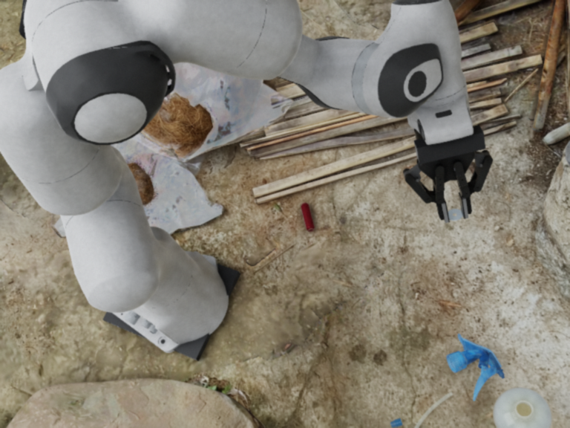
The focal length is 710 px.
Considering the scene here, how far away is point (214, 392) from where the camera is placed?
1150 mm

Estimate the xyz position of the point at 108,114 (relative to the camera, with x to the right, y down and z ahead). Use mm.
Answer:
(-160, -90, 644)

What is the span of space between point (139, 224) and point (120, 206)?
0.115ft

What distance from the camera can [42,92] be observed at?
0.713 metres

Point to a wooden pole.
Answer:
(539, 124)

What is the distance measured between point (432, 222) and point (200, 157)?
479mm

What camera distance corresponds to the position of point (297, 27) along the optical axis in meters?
0.746

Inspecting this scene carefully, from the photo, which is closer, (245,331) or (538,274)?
(538,274)

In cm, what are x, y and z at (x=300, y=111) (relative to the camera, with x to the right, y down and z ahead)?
(3.0, -20.1, 139.5)

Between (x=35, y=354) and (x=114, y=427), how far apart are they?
23.4 centimetres

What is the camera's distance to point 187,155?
4.361 feet

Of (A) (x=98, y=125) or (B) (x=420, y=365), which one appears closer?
(A) (x=98, y=125)

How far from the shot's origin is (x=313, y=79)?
0.949m

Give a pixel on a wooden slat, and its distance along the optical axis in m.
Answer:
[362, 120], 1.335 m

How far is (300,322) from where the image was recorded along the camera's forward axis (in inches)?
47.66

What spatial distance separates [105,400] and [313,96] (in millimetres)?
617

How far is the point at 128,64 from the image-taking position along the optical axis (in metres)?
0.640

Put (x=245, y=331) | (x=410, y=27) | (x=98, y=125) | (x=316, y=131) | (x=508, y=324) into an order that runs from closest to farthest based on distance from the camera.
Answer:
(x=98, y=125) < (x=410, y=27) < (x=508, y=324) < (x=245, y=331) < (x=316, y=131)

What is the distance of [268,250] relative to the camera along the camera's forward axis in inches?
50.66
